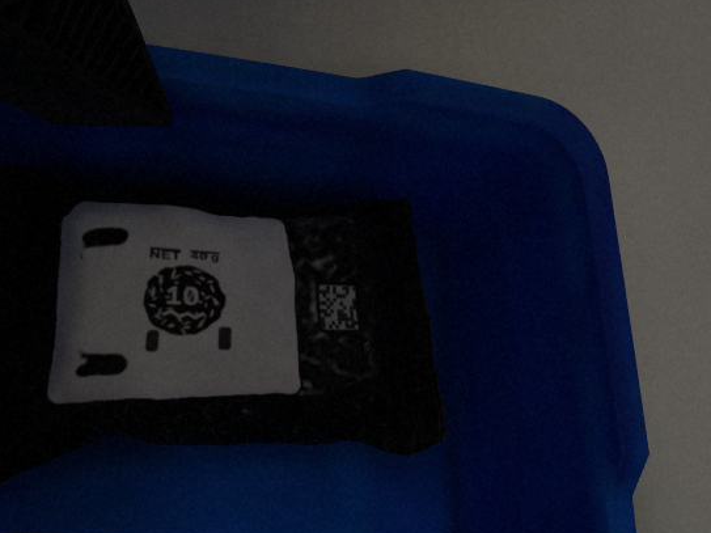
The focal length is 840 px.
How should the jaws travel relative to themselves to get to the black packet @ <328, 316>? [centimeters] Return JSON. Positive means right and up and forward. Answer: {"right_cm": 3, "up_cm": 0, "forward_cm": 8}
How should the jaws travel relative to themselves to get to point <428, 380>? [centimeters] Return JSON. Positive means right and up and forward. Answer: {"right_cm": 6, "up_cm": -2, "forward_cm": 10}
